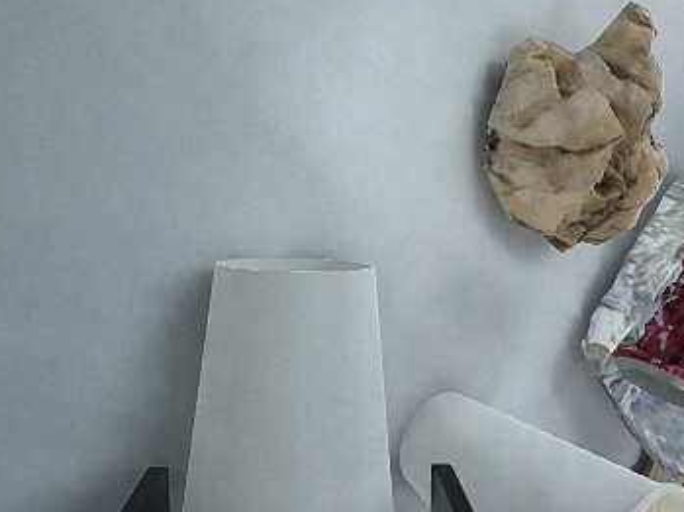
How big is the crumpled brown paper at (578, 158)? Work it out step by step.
Actual size ~ 10.0 cm
Opposite edges: (561, 47), (591, 243)
Size in the image = sqrt((591 - 561)**2 + (243 - 47)**2) = 198 px
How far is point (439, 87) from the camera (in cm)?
21.3
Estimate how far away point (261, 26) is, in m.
0.167
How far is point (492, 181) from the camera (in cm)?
23.2
